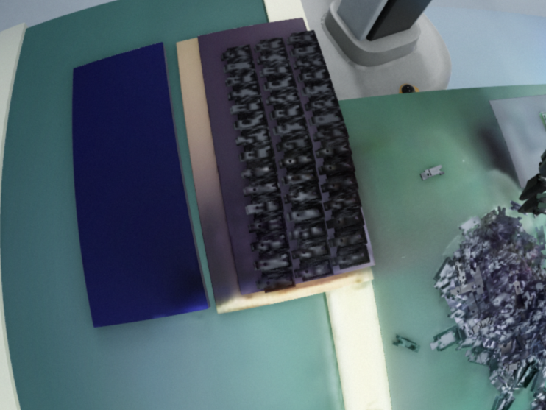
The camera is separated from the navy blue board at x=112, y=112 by 385 millimeters.
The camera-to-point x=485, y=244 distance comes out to 372 millimeters.
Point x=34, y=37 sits 433 millimeters from the camera.
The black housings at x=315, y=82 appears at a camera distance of 388 millimeters.
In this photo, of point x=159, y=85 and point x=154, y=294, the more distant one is point x=159, y=85.
